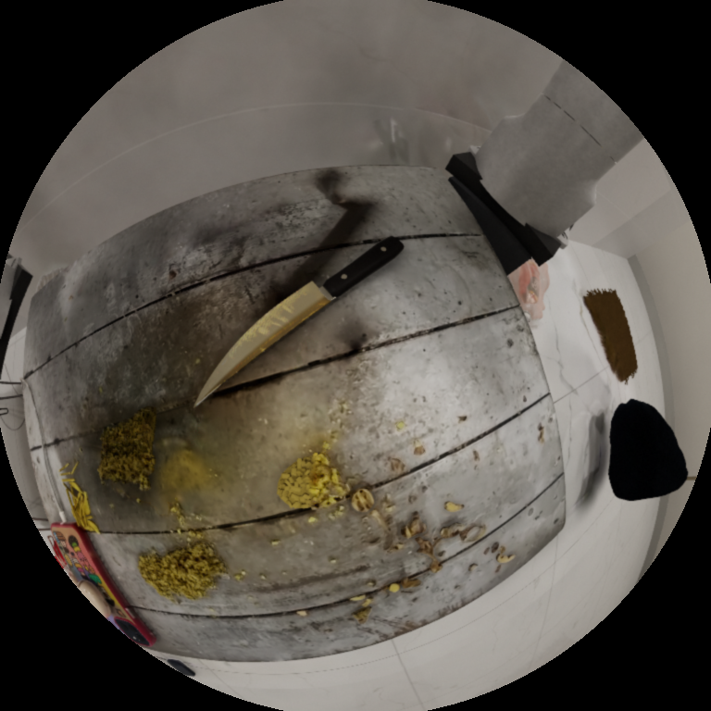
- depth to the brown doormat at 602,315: 0.684m
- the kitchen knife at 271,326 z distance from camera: 0.161m
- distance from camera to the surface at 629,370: 0.670m
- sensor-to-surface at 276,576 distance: 0.126m
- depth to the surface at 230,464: 0.141m
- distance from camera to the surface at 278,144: 0.304m
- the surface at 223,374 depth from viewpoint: 0.150m
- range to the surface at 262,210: 0.185m
